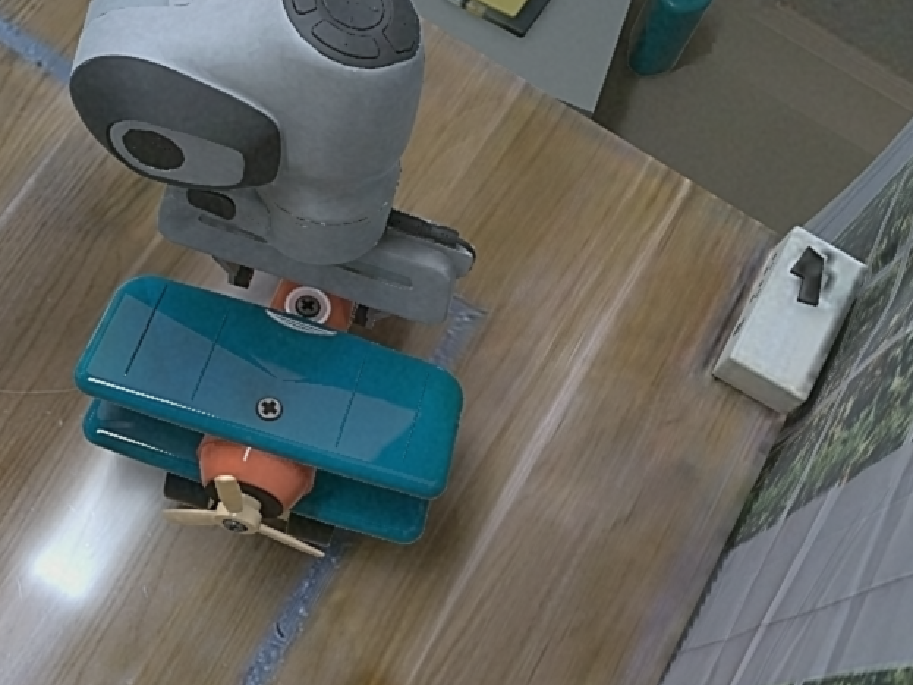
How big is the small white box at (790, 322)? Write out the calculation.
Real size ≈ 14.5 cm
Edge pixels: (753, 398), (830, 245)
Apparent size = √((830 − 753)² + (398 − 245)²) = 171 px
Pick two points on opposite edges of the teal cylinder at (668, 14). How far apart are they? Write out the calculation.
Real size ≈ 10.3 cm
Edge pixels: (644, 2), (696, 28)
Apparent size = √((696 − 644)² + (28 − 2)²) = 58 px
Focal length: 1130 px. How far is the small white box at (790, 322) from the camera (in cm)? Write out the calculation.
Depth = focal length × real size ÷ apparent size = 1130 × 14.5 ÷ 171 = 95.8 cm
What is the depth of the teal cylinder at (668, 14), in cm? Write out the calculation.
Depth = focal length × real size ÷ apparent size = 1130 × 10.3 ÷ 58 = 200.7 cm
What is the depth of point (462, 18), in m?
1.655
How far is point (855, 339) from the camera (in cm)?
94.7
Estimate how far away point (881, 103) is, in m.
2.101
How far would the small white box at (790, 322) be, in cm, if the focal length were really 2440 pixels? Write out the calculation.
Depth = focal length × real size ÷ apparent size = 2440 × 14.5 ÷ 171 = 206.9 cm
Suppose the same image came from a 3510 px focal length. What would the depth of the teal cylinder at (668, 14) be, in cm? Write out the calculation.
Depth = focal length × real size ÷ apparent size = 3510 × 10.3 ÷ 58 = 623.3 cm
